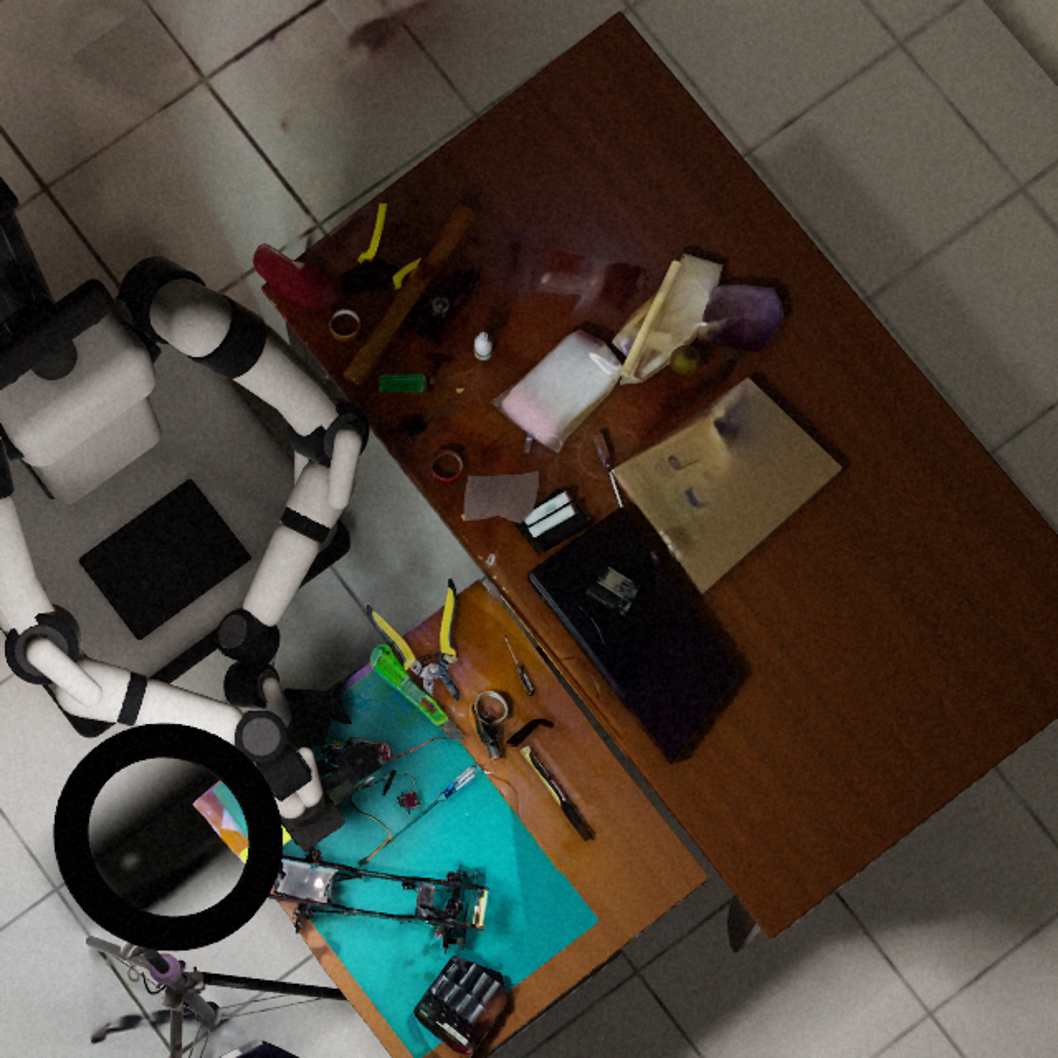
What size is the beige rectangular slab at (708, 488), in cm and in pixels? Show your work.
Real size: about 24.6 cm
Edge pixels: (656, 533), (790, 418)
Apparent size = sqrt((790 - 656)^2 + (533 - 418)^2) = 177 px
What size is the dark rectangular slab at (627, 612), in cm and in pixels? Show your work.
Real size: about 30.0 cm
Edge pixels: (572, 540), (708, 716)
Apparent size = sqrt((708 - 572)^2 + (716 - 540)^2) = 222 px
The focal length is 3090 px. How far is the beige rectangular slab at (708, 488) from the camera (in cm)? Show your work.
Distance from the camera = focal length * real size / apparent size = 3090 * 24.6 / 177 = 429.5 cm
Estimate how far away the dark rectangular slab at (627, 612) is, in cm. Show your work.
Distance from the camera = focal length * real size / apparent size = 3090 * 30.0 / 222 = 417.6 cm
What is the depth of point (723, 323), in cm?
425.2
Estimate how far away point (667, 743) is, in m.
4.096
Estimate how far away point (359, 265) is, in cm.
428.5
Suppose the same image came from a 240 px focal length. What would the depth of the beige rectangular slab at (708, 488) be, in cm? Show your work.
Distance from the camera = focal length * real size / apparent size = 240 * 24.6 / 177 = 33.4 cm
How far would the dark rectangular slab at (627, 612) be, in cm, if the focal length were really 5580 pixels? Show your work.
Distance from the camera = focal length * real size / apparent size = 5580 * 30.0 / 222 = 754.1 cm
